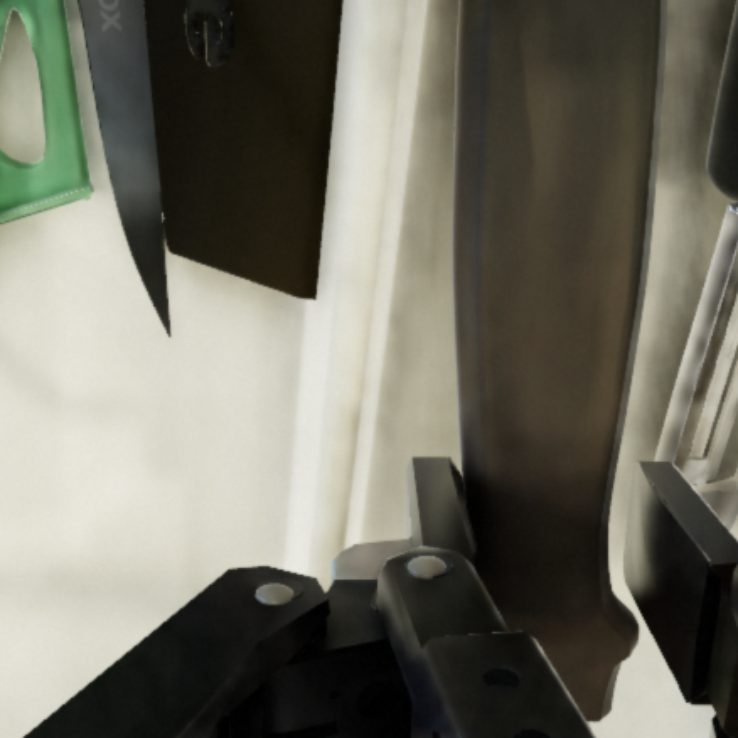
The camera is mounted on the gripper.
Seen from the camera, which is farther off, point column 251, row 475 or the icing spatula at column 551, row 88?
Point column 251, row 475 is further away.
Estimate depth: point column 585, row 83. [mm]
The depth is 140 mm.
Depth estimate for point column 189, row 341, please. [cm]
Its depth is about 19.7 cm.
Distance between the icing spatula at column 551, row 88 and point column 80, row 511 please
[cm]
roughly 13.5 cm
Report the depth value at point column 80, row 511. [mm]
Depth: 217 mm.
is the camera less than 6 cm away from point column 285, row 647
no
